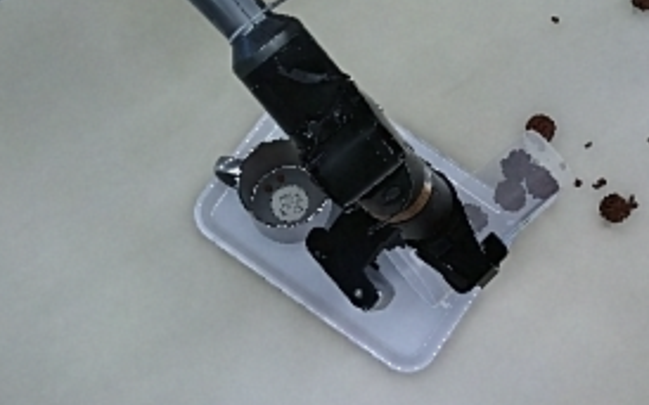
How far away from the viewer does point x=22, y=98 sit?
38.8 inches
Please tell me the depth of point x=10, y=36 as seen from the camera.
39.4 inches
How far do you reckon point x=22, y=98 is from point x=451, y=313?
18.4 inches
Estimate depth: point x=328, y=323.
35.6 inches
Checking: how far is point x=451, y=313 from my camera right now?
35.7 inches
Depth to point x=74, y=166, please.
38.0 inches
